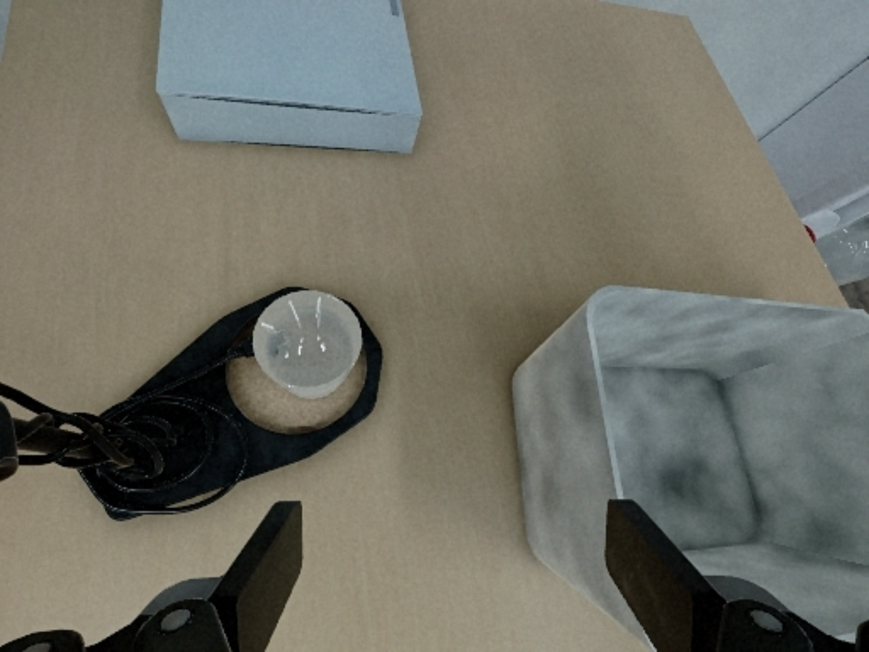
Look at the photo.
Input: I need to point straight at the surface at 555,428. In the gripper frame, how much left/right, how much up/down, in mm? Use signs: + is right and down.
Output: 87, 35
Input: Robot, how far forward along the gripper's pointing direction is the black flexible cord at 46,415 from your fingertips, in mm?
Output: 44
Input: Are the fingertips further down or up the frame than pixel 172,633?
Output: up
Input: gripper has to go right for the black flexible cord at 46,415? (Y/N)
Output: N
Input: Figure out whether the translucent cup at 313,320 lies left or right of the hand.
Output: left
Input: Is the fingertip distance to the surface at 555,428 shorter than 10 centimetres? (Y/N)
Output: N
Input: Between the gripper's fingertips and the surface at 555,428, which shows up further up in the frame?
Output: the surface at 555,428
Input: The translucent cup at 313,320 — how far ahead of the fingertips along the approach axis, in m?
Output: 0.206
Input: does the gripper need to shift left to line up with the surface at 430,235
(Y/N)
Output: Y
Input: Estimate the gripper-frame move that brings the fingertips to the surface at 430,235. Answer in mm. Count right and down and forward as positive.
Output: -11, -132, 317
